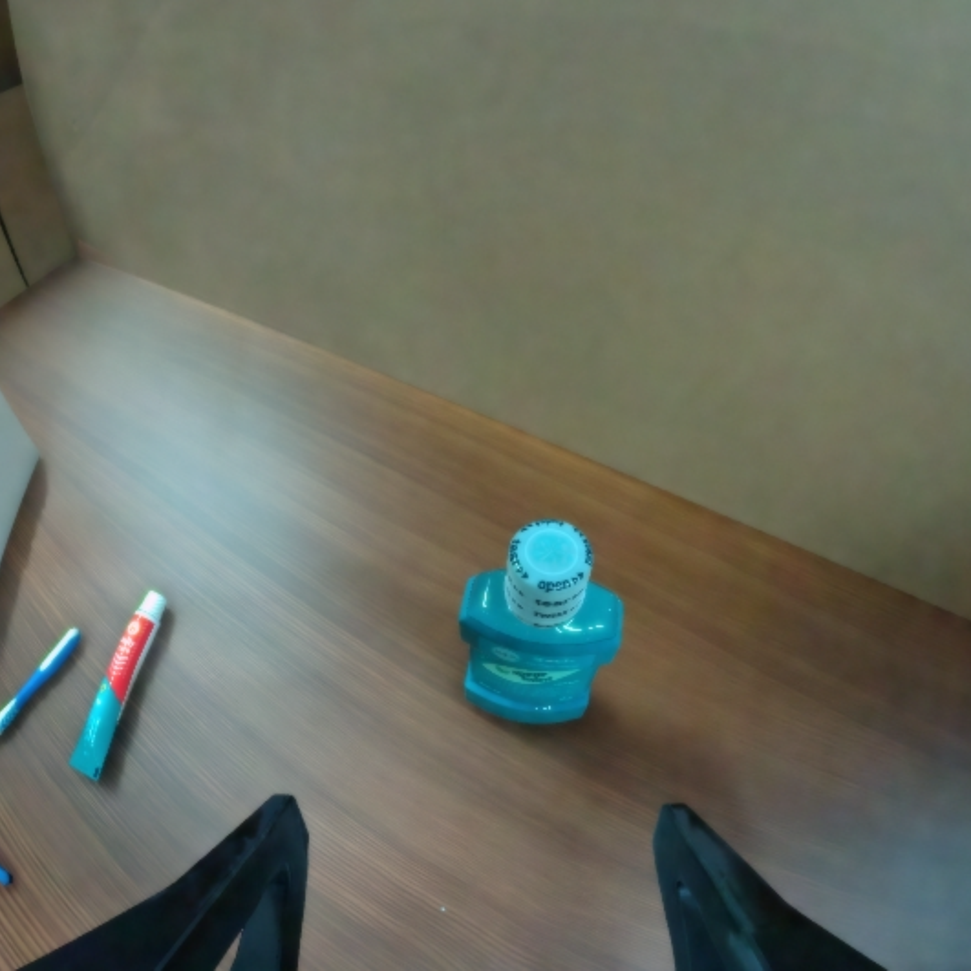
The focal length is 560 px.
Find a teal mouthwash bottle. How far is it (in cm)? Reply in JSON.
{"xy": [531, 675], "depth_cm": 26.2}
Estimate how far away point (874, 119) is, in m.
0.210
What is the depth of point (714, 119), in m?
0.256
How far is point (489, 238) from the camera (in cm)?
38.2
